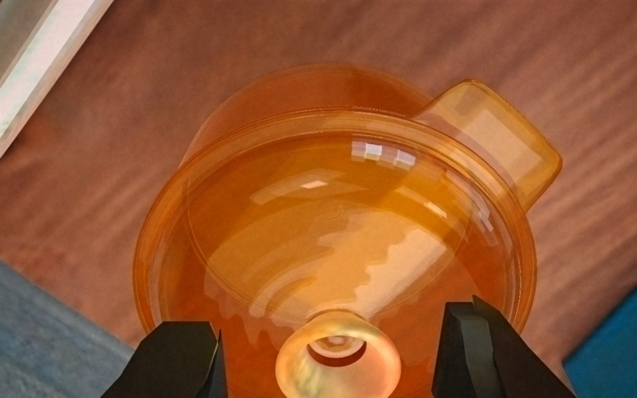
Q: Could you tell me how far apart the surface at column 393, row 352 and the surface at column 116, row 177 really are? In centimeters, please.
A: 9.1 cm
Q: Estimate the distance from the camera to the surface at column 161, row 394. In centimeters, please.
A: 9.8 cm
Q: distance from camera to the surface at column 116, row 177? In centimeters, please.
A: 16.6 cm
